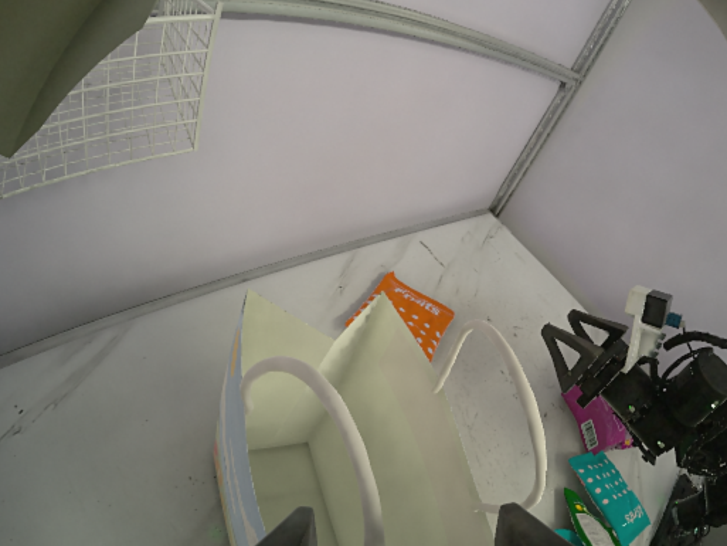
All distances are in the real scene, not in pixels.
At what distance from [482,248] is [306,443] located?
54.8 centimetres

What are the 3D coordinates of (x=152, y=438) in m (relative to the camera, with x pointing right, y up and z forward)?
(-0.233, -0.176, 0.369)

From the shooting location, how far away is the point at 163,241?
0.437 metres

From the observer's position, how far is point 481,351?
60.4cm

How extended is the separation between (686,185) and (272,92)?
0.743m

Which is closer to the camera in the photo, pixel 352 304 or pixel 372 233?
pixel 352 304

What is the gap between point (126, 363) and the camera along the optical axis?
0.416m

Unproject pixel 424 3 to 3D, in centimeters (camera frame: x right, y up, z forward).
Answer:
(6.7, 32.4, 40.2)

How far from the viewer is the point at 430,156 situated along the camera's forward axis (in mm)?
641

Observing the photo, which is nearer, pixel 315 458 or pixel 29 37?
pixel 29 37

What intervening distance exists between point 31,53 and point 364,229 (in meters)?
0.695

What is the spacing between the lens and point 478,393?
544mm

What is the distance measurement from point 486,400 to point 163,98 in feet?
1.806

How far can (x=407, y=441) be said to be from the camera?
0.244 metres

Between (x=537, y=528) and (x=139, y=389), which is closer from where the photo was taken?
(x=537, y=528)

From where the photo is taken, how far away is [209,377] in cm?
44.2

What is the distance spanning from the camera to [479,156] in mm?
736
